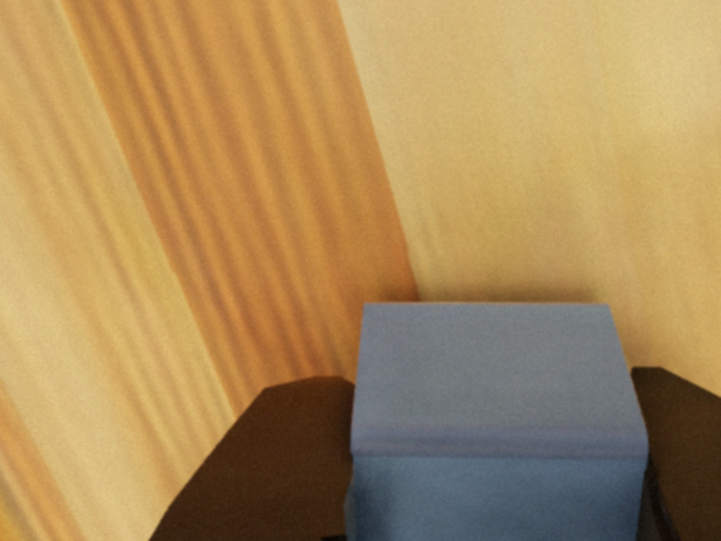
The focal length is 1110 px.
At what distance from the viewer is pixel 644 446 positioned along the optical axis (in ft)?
0.353

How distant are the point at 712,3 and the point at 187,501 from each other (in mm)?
83

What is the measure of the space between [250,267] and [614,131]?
51mm

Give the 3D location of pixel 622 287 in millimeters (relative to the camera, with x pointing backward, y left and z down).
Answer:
(-149, -36, 2)

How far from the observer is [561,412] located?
0.366 feet

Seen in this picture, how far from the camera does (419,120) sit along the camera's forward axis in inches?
5.46

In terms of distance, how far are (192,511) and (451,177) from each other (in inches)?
2.35

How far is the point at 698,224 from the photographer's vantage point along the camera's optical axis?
0.144 m

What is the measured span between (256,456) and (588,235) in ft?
0.192

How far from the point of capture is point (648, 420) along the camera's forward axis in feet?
0.384

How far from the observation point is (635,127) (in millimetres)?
138

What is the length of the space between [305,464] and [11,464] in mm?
76

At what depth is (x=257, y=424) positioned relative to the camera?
0.116 meters

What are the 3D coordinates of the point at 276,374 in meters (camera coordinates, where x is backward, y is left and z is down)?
(-0.158, 0.012, 0.015)

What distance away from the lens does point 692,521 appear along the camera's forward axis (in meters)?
0.101

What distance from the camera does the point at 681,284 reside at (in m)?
0.148

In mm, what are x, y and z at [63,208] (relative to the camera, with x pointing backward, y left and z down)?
(-146, 38, -8)

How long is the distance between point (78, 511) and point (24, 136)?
2.41 inches
